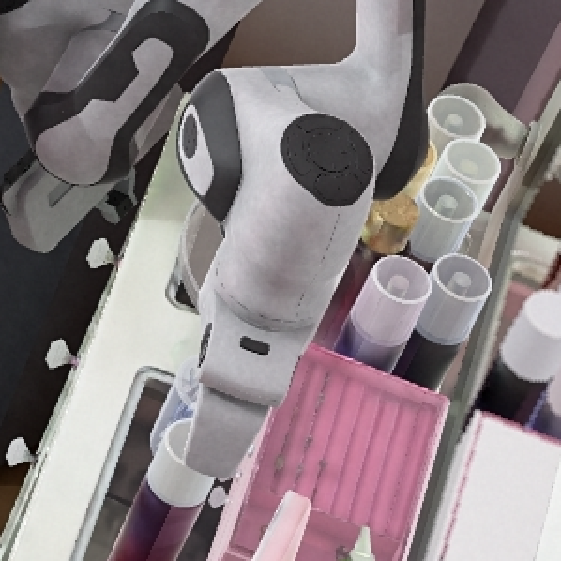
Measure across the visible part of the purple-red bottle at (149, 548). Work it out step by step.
Actual size: about 4.7 cm
Endpoints: (118, 535), (174, 560)
Apparent size = sqrt((174 - 118)^2 + (560 - 535)^2) = 61 px
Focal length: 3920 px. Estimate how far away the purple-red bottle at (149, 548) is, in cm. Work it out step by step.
Depth = focal length * actual size / apparent size = 3920 * 4.7 / 61 = 302.0 cm
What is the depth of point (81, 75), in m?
3.274
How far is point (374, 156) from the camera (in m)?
2.789
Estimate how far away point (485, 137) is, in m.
3.305
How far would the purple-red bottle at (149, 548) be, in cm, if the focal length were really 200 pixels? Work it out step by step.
Depth = focal length * actual size / apparent size = 200 * 4.7 / 61 = 15.4 cm
